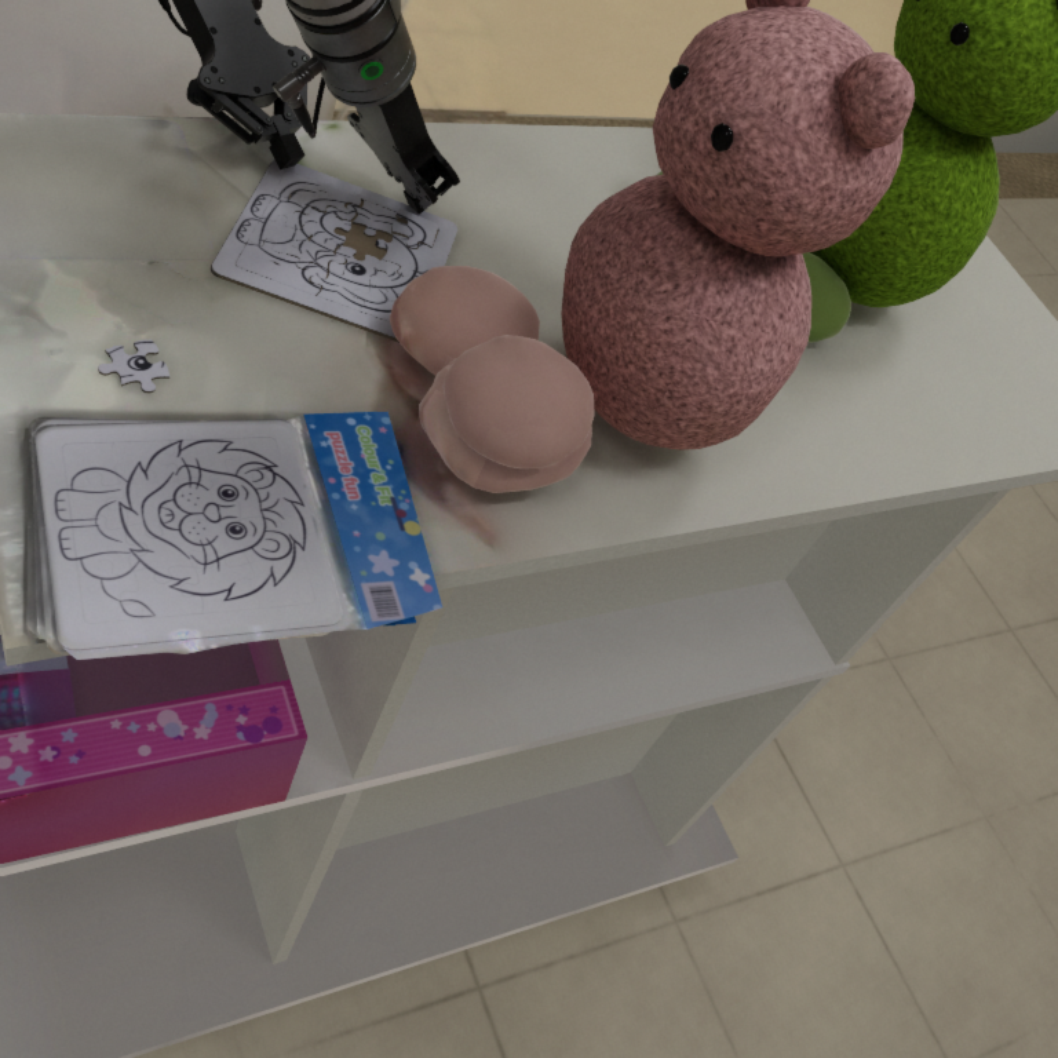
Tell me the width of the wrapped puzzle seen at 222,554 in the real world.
7.6 inches

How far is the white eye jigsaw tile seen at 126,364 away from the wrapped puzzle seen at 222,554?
5.9 inches

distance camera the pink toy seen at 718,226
25.2 inches

